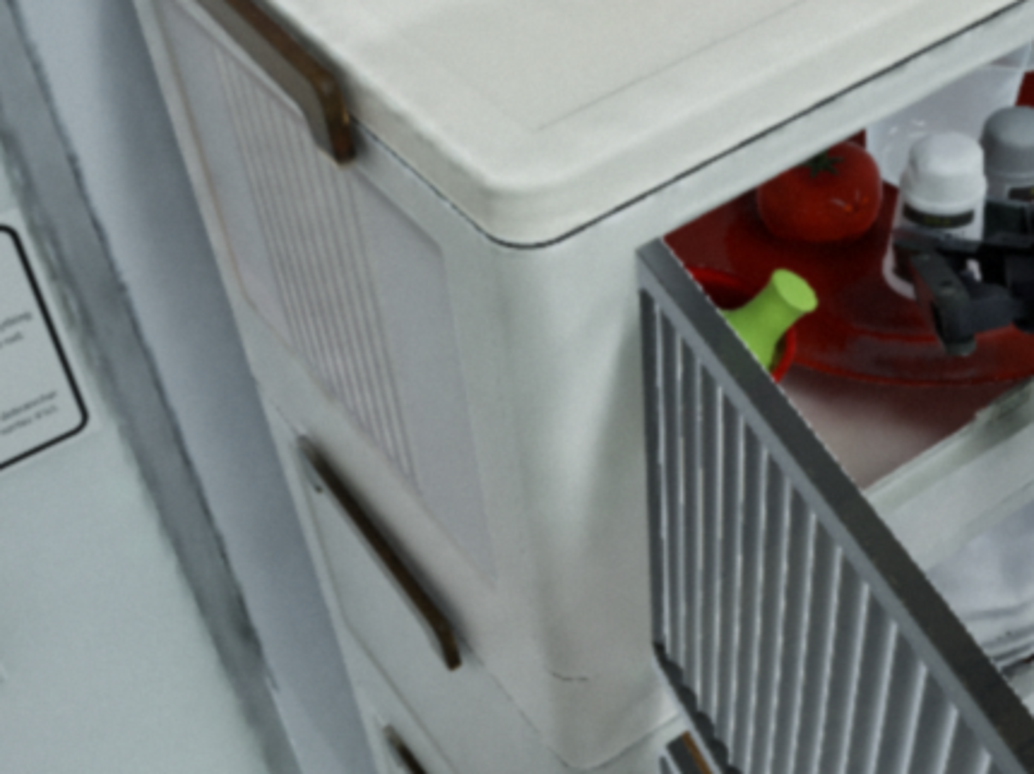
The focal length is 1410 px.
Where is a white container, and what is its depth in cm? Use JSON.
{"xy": [955, 195], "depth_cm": 60.9}
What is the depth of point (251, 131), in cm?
51.8
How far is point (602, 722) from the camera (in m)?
0.527
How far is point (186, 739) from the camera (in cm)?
92.3
